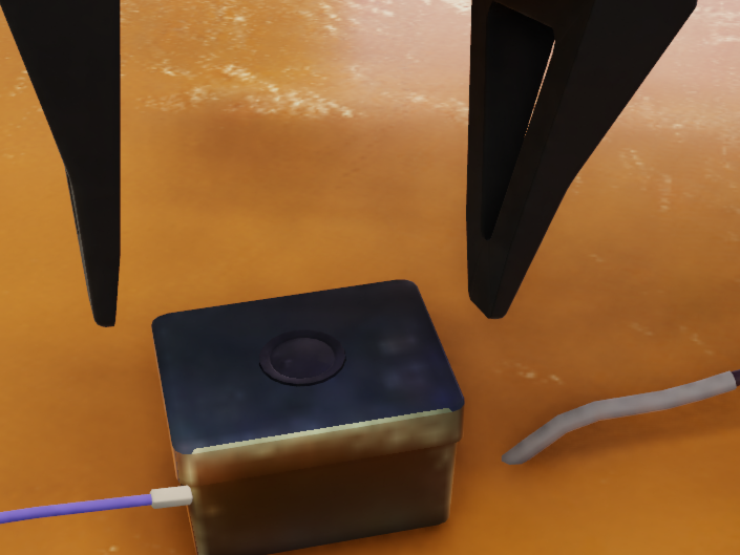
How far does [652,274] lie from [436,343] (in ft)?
0.288

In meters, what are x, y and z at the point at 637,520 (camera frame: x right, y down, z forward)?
(0.051, 0.046, 0.291)

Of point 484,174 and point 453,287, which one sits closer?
point 484,174

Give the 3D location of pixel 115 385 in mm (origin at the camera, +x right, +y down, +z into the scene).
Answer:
(-54, 23, 326)

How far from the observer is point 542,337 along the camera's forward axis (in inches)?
13.28

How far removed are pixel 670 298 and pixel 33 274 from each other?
0.148 m

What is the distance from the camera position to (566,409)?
1.042ft

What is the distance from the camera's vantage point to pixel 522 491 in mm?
298

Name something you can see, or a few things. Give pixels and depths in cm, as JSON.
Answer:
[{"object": "black box module", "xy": [258, 396], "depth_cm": 27.5}]

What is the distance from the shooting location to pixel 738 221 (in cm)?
37.2

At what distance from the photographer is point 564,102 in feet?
0.884

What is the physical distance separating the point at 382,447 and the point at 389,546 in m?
0.024

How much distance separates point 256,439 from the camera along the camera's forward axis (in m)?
0.266

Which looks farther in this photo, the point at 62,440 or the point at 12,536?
the point at 62,440

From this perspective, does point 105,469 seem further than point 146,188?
No

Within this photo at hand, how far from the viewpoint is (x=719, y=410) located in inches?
12.45

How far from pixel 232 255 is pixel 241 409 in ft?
0.319

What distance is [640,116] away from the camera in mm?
414
